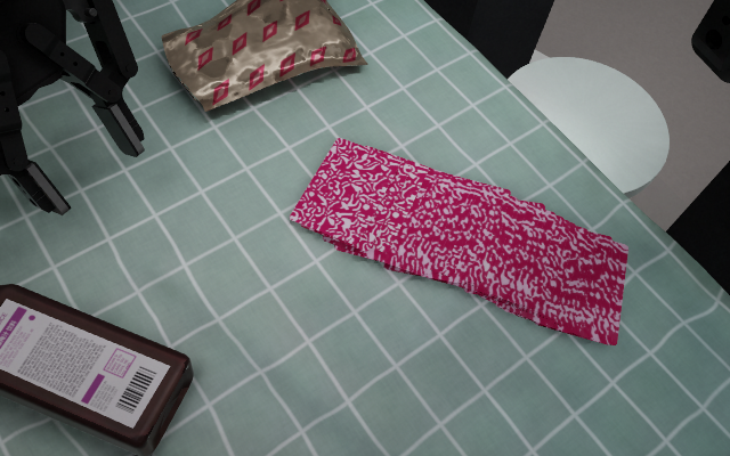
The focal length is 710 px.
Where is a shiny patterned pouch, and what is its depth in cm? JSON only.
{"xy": [301, 37], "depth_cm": 58.0}
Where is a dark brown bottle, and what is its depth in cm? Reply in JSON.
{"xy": [123, 389], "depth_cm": 41.6}
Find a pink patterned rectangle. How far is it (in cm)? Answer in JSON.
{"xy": [339, 182], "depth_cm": 54.1}
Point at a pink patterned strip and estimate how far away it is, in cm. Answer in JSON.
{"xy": [590, 302], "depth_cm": 51.1}
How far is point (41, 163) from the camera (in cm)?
53.4
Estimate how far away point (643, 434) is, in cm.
46.7
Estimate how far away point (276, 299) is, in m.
0.495
